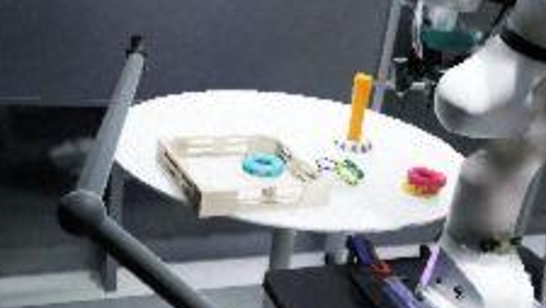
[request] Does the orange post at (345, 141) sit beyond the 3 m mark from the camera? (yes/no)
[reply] No
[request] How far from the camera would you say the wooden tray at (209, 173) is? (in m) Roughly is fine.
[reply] 1.6 m
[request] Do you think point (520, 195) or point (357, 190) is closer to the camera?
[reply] Point (520, 195)
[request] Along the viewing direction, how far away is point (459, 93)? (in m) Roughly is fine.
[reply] 1.0 m
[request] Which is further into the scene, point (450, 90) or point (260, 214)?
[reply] Point (260, 214)
